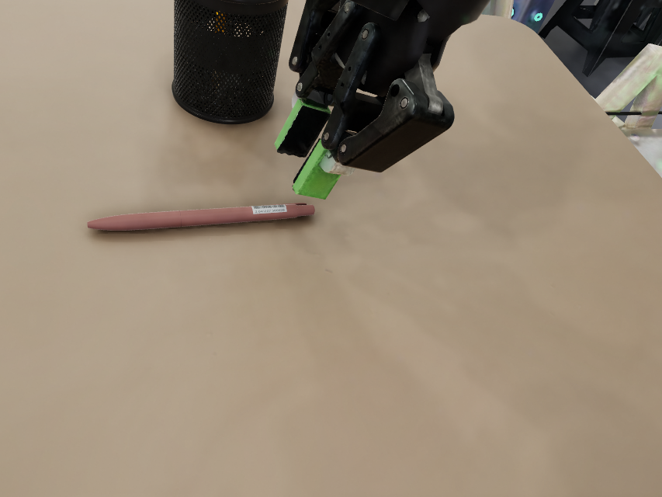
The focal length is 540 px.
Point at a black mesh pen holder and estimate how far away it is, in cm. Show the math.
Pixel: (259, 55)
Endpoints: (173, 59), (277, 62)
Apparent span = √((277 − 173)² + (62 − 59)²) = 104 px
Real span ≈ 7.7 cm
Distance from the camera = focal length × real span / apparent span = 540 × 7.7 / 104 = 40.0 cm
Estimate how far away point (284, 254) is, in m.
0.346
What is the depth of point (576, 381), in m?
0.326
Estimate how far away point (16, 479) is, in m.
0.234
